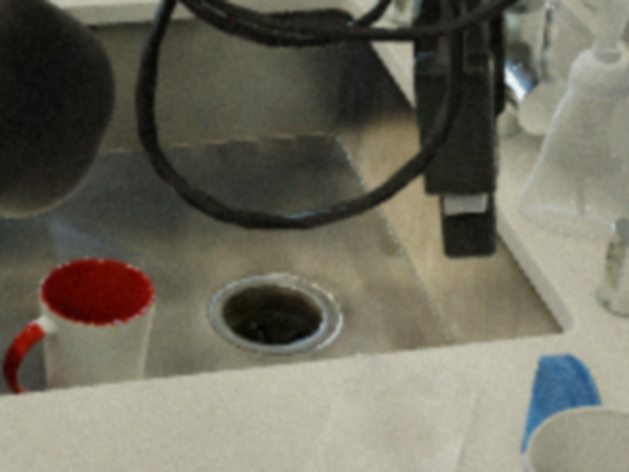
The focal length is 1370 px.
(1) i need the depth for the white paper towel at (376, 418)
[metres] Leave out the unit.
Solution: 0.836
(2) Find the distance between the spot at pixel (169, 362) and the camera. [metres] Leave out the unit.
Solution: 1.138
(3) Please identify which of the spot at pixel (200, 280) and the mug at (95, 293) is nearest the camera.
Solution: mug at (95, 293)
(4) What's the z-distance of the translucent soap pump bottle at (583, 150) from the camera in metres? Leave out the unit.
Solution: 0.979
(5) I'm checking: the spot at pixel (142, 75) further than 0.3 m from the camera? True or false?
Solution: true
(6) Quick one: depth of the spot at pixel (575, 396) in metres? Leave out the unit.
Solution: 0.749
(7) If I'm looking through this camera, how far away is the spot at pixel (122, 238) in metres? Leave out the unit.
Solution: 1.283
